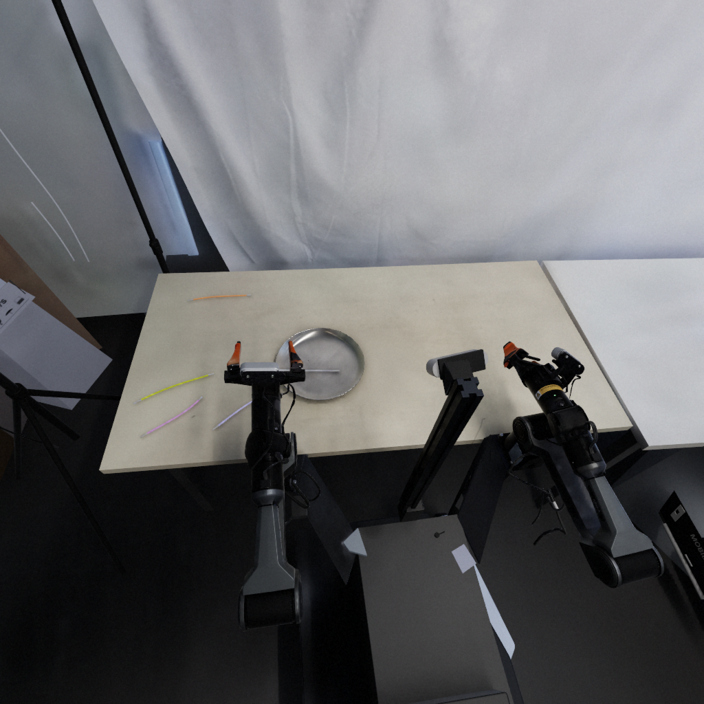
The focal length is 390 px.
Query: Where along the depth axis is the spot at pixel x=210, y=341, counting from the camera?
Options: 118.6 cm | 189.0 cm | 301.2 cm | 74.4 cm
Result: 118.6 cm
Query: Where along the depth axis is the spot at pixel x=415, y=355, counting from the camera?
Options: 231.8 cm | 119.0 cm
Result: 119.0 cm
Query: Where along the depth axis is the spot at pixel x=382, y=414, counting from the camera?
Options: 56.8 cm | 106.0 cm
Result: 106.0 cm
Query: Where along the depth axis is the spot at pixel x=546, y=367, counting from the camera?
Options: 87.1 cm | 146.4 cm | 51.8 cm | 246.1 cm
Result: 87.1 cm
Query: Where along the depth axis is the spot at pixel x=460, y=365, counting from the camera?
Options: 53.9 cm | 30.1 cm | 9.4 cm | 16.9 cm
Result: 53.9 cm
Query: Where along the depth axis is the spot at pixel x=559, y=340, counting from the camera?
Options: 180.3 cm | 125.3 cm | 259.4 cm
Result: 125.3 cm
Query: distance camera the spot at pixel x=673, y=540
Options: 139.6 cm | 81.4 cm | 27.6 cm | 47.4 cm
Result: 139.6 cm
